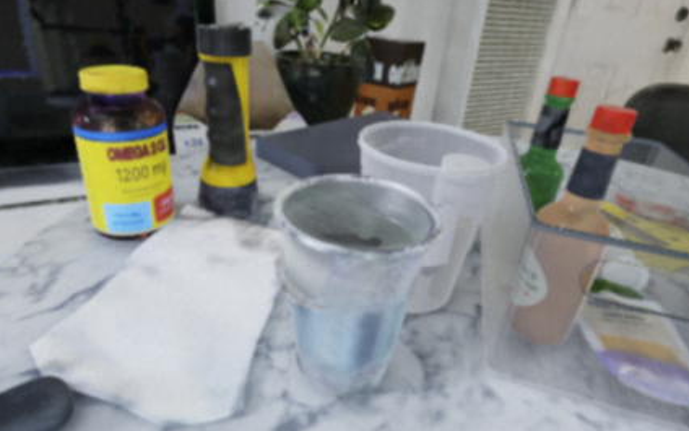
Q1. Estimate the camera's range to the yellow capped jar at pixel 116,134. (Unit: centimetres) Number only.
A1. 35.7

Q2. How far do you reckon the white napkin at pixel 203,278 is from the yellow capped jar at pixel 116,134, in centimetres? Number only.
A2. 14.8

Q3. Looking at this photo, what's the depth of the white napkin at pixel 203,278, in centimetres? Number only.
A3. 37.2

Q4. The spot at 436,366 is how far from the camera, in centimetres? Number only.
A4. 31.7

